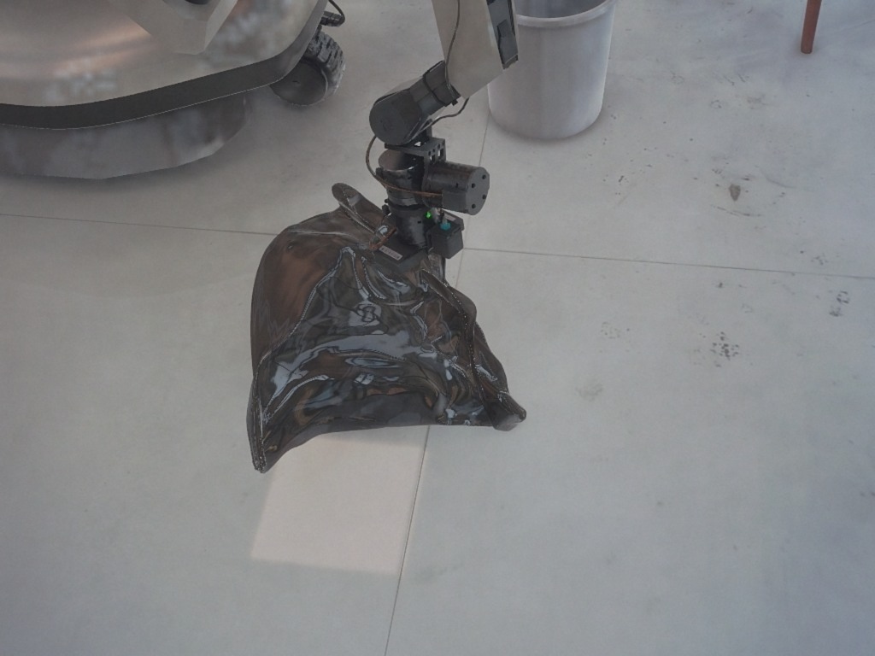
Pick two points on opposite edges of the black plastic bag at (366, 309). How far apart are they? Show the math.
Physical size ≈ 32.2 cm
Edge pixels: (345, 183), (387, 427)
Apparent size = √((387 − 345)² + (427 − 183)²) = 248 px
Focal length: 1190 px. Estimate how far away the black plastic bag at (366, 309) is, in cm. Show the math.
Depth = focal length × physical size / apparent size = 1190 × 32.2 / 248 = 154.5 cm
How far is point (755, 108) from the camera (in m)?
1.928
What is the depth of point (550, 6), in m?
1.931
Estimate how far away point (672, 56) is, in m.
2.028
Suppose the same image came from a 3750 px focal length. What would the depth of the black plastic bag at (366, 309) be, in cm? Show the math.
Depth = focal length × physical size / apparent size = 3750 × 32.2 / 248 = 486.9 cm
